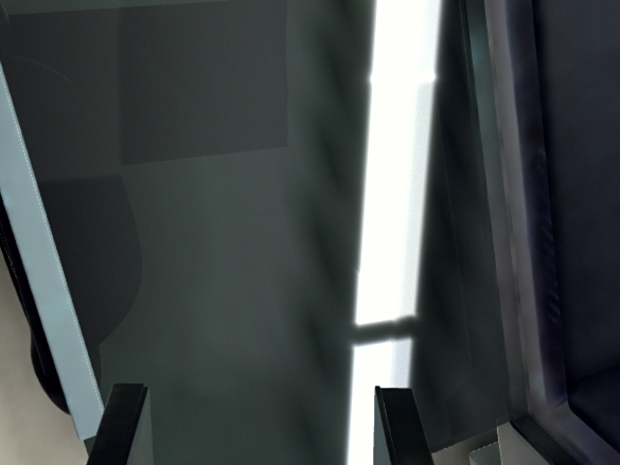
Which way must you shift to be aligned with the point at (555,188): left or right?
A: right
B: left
A
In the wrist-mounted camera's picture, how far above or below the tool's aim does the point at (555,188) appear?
0.7 centimetres up.
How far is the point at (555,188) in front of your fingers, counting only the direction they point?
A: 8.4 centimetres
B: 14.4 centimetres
B
